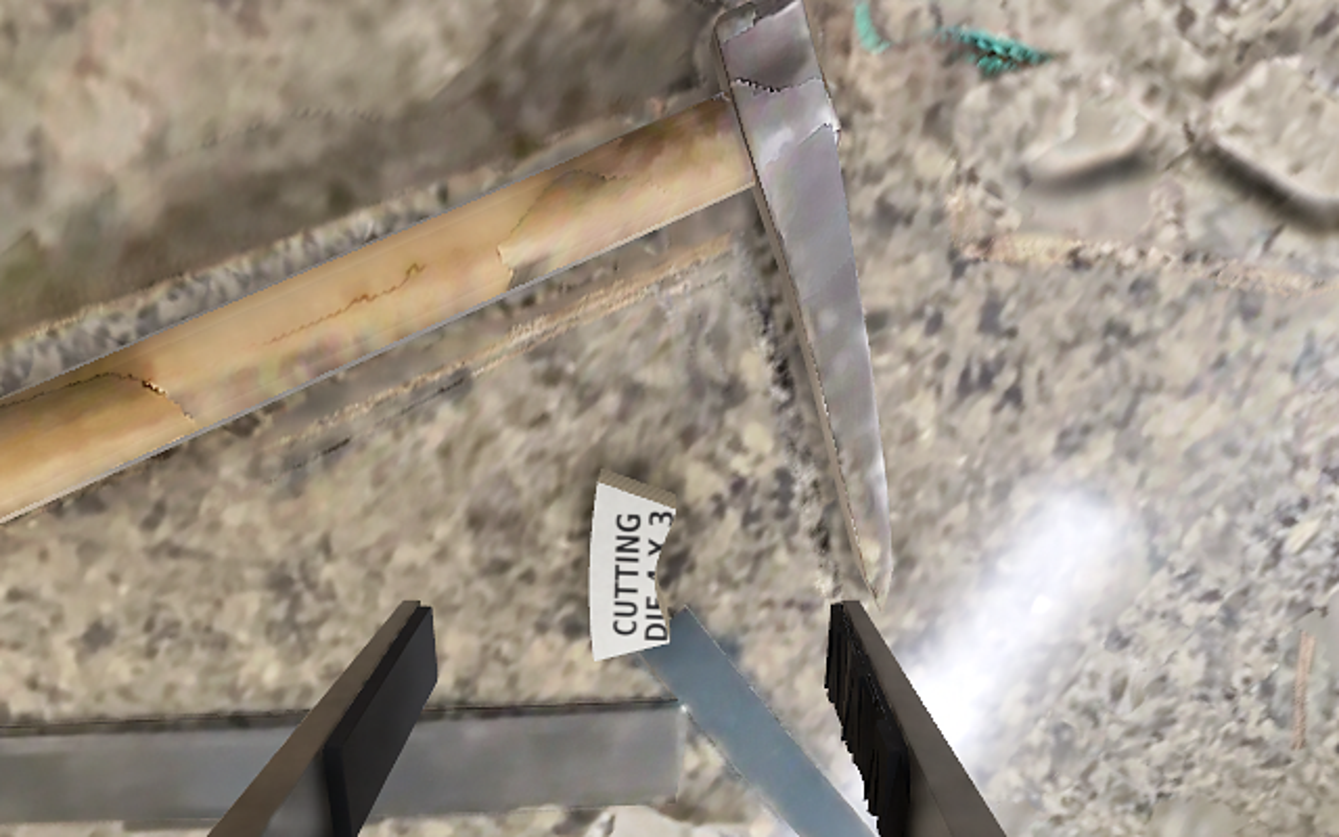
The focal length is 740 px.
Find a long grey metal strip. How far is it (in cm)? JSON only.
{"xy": [591, 739], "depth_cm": 23.2}
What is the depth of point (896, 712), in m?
0.13
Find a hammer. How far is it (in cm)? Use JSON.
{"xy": [57, 430], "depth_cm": 18.7}
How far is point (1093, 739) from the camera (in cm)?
23.5
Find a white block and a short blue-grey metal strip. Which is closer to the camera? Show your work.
White block: pixel (628, 534), depth ≈ 20.4 cm
Short blue-grey metal strip: pixel (716, 695), depth ≈ 22.7 cm
Depths: 20.4 < 22.7
Answer: white block
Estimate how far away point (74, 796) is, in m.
0.24
